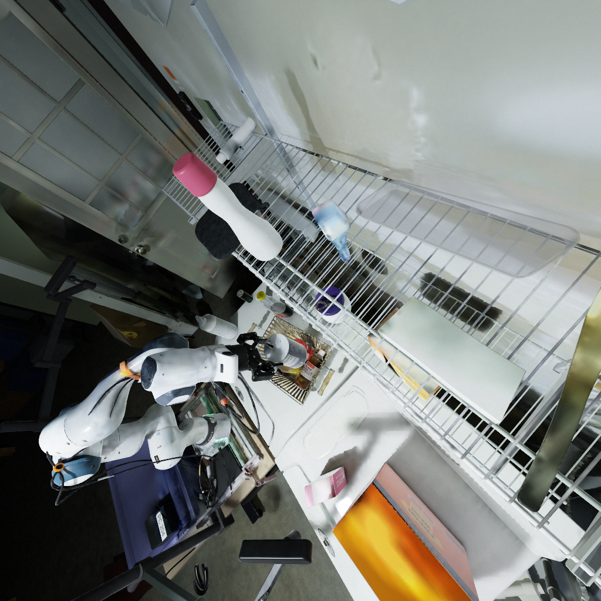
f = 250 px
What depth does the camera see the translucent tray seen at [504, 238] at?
13.7 inches, roughly.

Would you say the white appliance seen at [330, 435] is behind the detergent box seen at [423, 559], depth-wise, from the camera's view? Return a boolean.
true

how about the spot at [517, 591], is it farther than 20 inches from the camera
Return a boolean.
true

